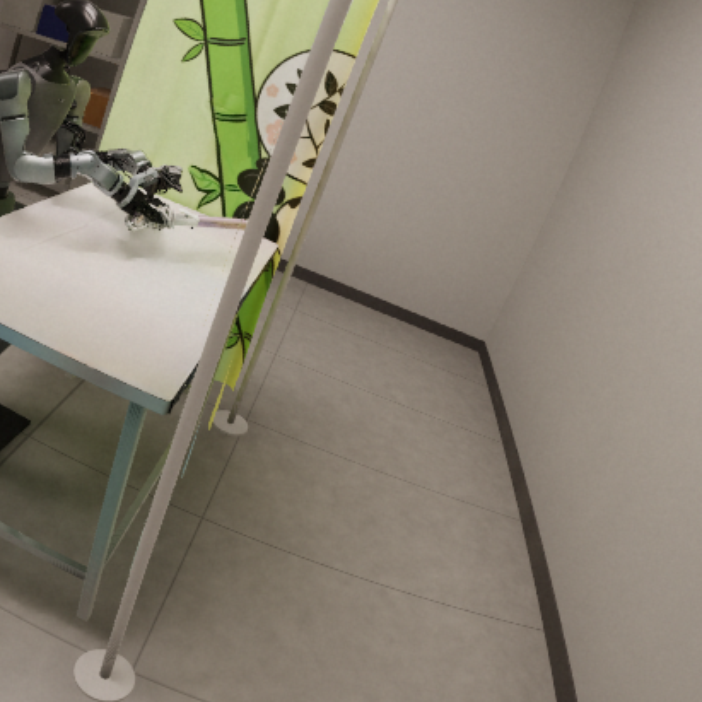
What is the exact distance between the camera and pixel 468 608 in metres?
1.884

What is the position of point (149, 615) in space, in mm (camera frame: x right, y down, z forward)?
(-484, 675, 1406)

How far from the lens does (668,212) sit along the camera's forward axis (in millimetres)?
2135

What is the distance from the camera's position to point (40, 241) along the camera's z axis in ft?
4.102

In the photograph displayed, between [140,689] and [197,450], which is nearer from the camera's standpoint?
[140,689]

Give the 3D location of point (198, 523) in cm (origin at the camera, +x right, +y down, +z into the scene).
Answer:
(-44.0, 52.0, 176.4)

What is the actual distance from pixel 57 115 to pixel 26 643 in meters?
1.242

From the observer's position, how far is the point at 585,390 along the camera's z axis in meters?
2.377

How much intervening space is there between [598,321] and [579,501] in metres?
0.784

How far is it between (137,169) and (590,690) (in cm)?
189.7

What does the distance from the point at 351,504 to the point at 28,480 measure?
1.078 metres

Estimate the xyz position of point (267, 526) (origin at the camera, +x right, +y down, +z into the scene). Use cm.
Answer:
(-25.1, 55.2, 187.6)

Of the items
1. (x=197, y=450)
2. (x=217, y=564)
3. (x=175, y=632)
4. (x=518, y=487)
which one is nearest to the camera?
(x=175, y=632)

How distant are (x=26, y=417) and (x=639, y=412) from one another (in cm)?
199.7

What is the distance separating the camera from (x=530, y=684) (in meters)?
1.668

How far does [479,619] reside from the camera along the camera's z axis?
185.7 centimetres

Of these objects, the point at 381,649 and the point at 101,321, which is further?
the point at 381,649

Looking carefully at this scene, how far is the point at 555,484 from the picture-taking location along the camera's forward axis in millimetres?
2311

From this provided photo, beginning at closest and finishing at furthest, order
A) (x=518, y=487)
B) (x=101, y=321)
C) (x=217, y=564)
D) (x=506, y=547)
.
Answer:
(x=101, y=321)
(x=217, y=564)
(x=506, y=547)
(x=518, y=487)

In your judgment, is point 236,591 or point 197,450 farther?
point 197,450

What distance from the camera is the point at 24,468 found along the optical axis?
1617mm

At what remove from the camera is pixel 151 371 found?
1.021 meters

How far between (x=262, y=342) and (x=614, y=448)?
126.8cm
